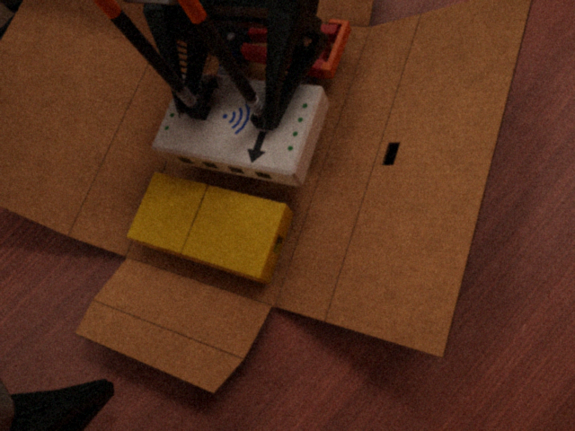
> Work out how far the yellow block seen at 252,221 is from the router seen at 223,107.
Roughly 0.095 meters in a straight line.
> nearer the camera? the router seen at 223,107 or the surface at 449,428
That's the surface at 449,428.
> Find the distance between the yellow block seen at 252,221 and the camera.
Depth: 0.358 meters.
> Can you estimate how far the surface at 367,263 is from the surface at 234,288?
Estimated: 0.114 meters.
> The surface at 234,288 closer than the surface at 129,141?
Yes.
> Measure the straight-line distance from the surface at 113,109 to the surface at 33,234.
My estimate is 0.147 meters.
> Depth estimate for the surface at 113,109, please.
Approximately 0.435 meters.
